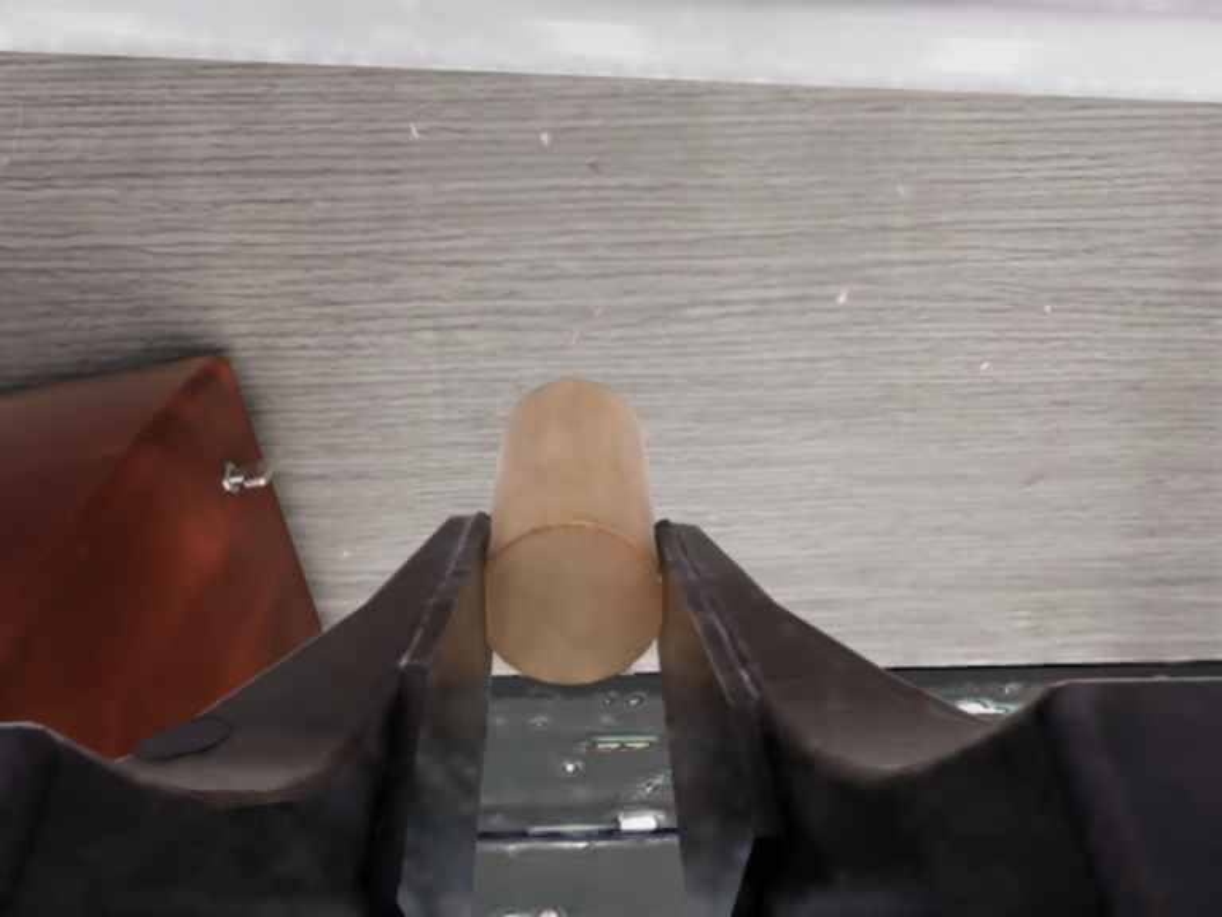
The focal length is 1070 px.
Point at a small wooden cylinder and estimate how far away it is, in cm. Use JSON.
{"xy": [579, 515], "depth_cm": 13.1}
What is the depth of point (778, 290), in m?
0.305
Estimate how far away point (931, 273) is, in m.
0.304
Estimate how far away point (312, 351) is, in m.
0.306
